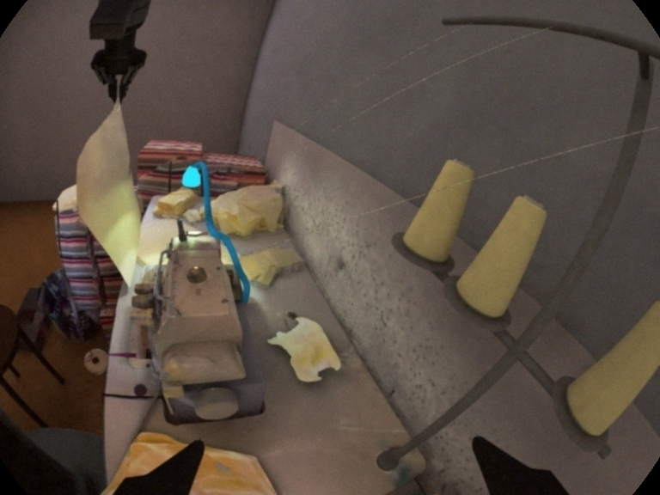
Between the thread cone located at (593, 399) and point (90, 397), the one more in the foreground is the thread cone located at (593, 399).
Between point (250, 479) and the large fabric panel located at (113, 223), the one lying at greater depth is the large fabric panel located at (113, 223).
Along the camera's viewing axis, point (243, 478) is 0.274 metres out.
From the lens, the overlock sewing machine located at (204, 349) is about 0.322 metres away.
The picture puts point (574, 422) at a depth of 0.123 metres.
The overlock sewing machine located at (204, 349) and the large fabric panel located at (113, 223) sit about 0.334 metres from each other.
The 3D distance between point (243, 478) and the thread cone located at (593, 399) comes to 0.427 metres.
